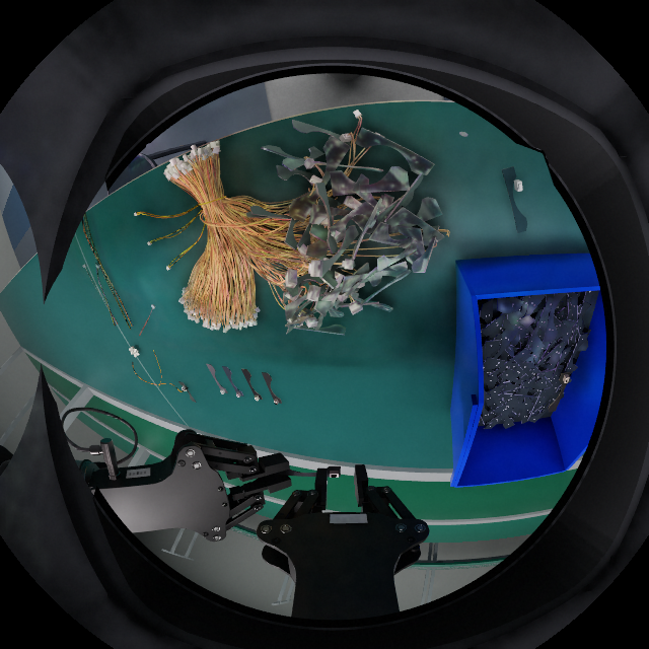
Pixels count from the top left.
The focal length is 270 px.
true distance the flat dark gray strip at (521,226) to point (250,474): 0.261 meters.
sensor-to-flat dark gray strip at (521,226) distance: 0.143 meters.
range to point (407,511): 0.122 meters.
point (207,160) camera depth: 0.145 meters.
